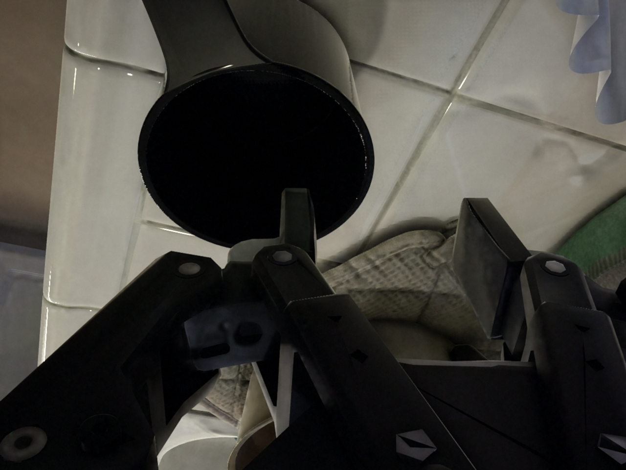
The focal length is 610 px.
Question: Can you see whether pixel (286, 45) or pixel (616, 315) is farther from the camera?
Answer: Pixel (286, 45) lies farther out.

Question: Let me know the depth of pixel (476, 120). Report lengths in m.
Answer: Depth: 0.264 metres.

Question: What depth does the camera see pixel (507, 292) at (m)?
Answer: I'd estimate 0.138 metres.

